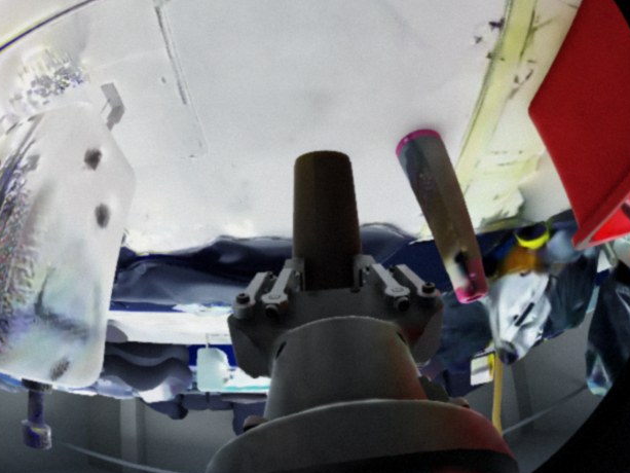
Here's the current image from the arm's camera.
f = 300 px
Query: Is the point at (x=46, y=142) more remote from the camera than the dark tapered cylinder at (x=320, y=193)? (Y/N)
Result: N.
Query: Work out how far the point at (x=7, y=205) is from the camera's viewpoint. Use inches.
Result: 3.5 inches.
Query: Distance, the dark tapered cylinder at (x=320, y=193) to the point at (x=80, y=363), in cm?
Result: 18.4 centimeters.
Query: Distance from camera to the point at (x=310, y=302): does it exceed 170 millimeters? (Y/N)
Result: N.
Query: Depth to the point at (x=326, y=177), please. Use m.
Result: 0.206 meters.
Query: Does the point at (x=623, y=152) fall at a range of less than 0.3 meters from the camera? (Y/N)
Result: Y.
